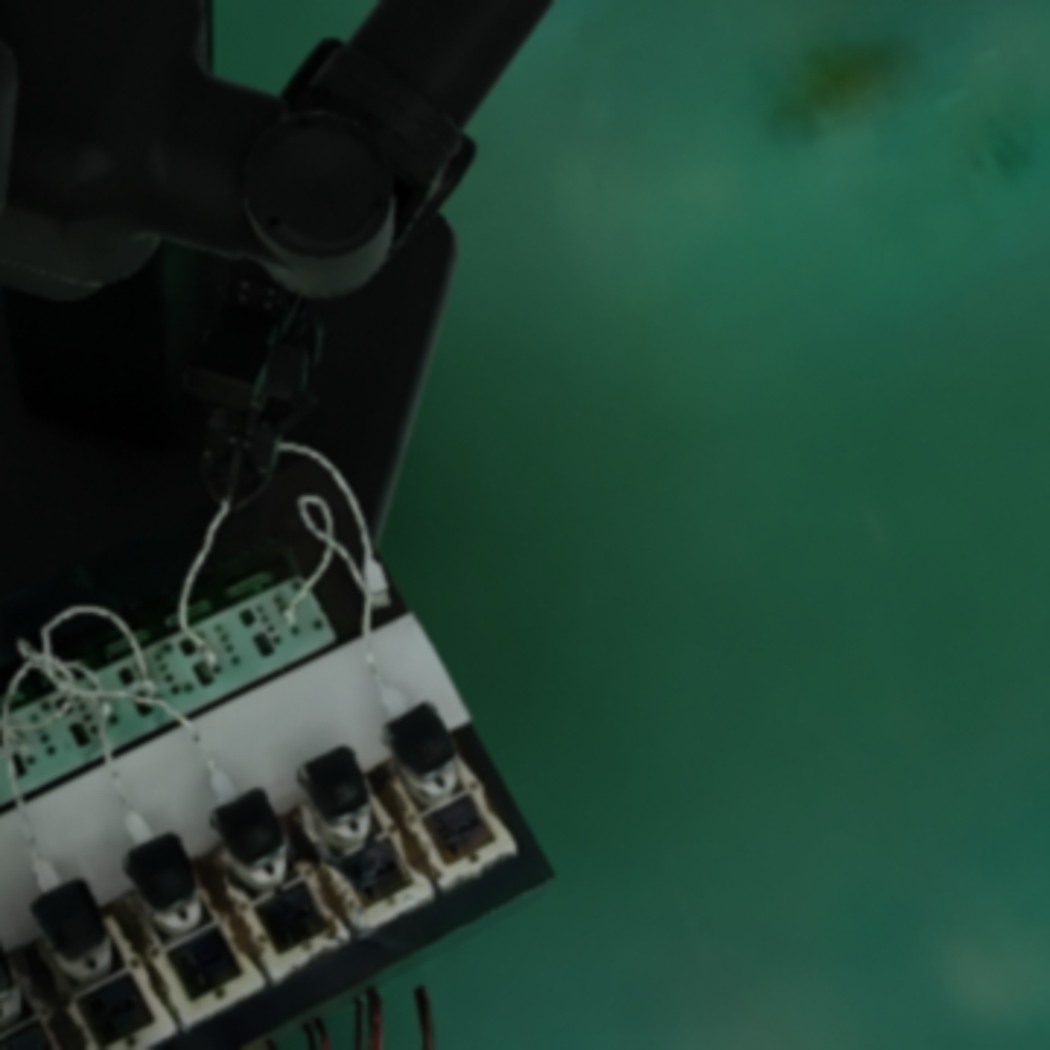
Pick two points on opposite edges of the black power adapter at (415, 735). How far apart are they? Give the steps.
Real size ≈ 5.9 cm
Edges: (403, 711), (438, 781)
Size in pixels = √((438 − 403)² + (781 − 711)²) = 78 px
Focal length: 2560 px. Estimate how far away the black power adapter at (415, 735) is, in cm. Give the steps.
Depth = focal length × real size / size in pixels = 2560 × 5.9 / 78 = 193.6 cm
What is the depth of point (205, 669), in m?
1.934
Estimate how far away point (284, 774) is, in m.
1.916
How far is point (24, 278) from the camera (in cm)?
167.7
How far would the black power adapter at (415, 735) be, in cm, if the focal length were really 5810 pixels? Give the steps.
Depth = focal length × real size / size in pixels = 5810 × 5.9 / 78 = 439.5 cm
